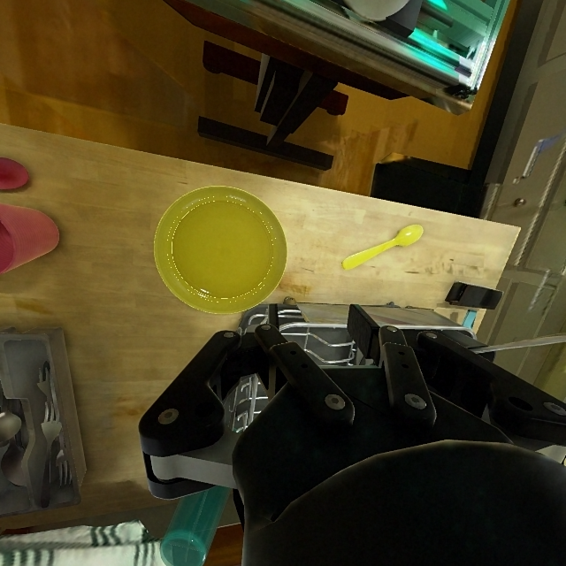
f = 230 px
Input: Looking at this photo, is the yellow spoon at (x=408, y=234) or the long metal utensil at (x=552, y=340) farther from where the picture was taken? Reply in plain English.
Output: That's the yellow spoon.
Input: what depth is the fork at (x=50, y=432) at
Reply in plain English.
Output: The fork at (x=50, y=432) sits about 33.6 cm away.
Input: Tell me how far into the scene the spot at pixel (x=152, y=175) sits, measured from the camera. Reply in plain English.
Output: I'd say 30.1 cm.
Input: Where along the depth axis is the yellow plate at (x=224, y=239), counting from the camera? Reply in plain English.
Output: The yellow plate at (x=224, y=239) sits about 34.3 cm away.
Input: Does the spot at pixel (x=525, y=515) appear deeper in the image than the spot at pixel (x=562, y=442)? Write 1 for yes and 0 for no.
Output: 0
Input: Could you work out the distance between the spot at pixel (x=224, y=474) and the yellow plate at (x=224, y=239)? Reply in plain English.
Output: It's about 31.1 cm.
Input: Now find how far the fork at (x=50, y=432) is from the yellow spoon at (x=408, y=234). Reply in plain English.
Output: Estimated: 63.7 cm.
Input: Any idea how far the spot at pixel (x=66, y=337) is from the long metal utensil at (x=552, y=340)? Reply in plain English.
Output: Straight line: 61.6 cm.
